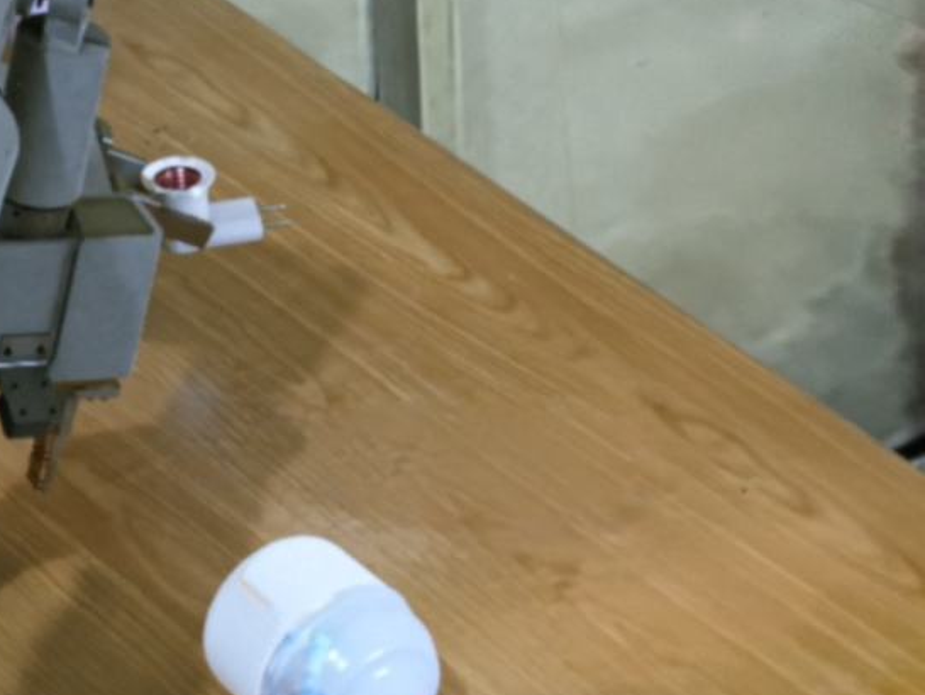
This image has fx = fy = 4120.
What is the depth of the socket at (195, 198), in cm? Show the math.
True size ≈ 8.0 cm
Edges: (143, 171), (262, 234)
Size in pixels = √((262 - 143)² + (234 - 171)²) = 135 px
Distance = focal length × true size / size in pixels = 4120 × 8.0 / 135 = 244.1 cm
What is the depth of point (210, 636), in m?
2.106
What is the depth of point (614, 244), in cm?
328.0
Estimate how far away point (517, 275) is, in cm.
248.7
